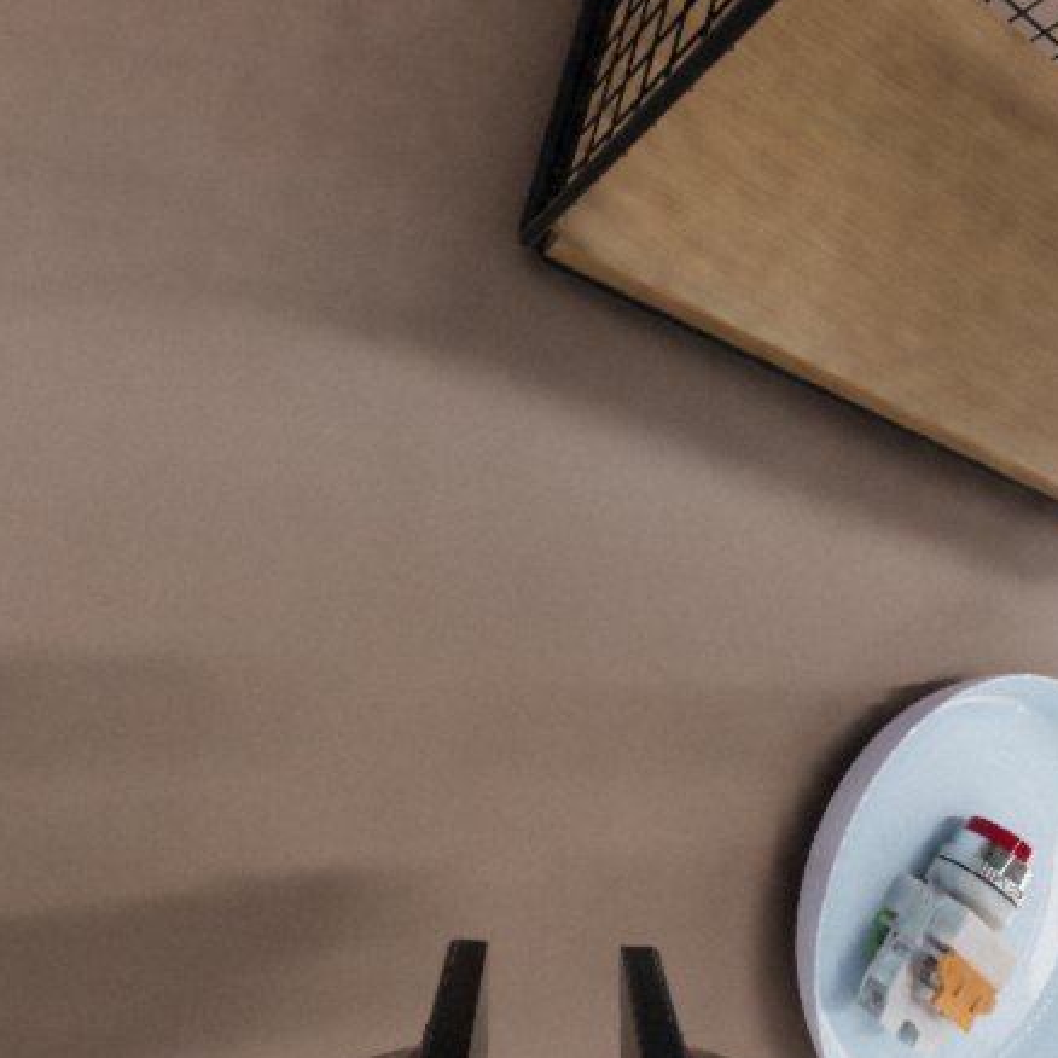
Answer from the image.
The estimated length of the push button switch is 8.4 centimetres.
